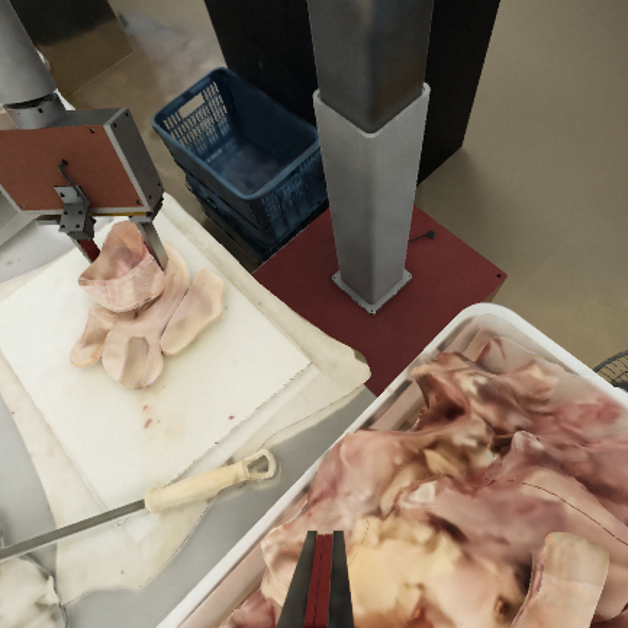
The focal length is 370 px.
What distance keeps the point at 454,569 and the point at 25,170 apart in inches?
20.33

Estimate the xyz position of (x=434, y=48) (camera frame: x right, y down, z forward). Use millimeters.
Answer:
(362, -757, 1194)

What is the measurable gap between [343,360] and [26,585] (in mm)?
412

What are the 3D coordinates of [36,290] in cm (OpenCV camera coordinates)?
(-37.5, -2.3, 55.3)

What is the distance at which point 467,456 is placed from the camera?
24.5 centimetres

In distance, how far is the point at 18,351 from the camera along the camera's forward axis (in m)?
0.52

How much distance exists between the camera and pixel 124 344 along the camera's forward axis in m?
0.47

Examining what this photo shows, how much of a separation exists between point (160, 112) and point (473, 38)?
1.04m

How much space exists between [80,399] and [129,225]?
0.23 m

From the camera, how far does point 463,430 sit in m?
0.24

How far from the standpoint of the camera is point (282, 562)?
0.20 meters

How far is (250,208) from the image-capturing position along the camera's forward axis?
1230 millimetres

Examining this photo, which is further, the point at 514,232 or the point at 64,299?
the point at 514,232

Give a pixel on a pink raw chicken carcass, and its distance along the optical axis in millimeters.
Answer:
(134, 356), 471 millimeters

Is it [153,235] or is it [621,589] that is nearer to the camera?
[621,589]

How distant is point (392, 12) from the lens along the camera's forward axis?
49.6 cm

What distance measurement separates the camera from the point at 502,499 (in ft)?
0.63

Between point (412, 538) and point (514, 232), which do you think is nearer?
point (412, 538)
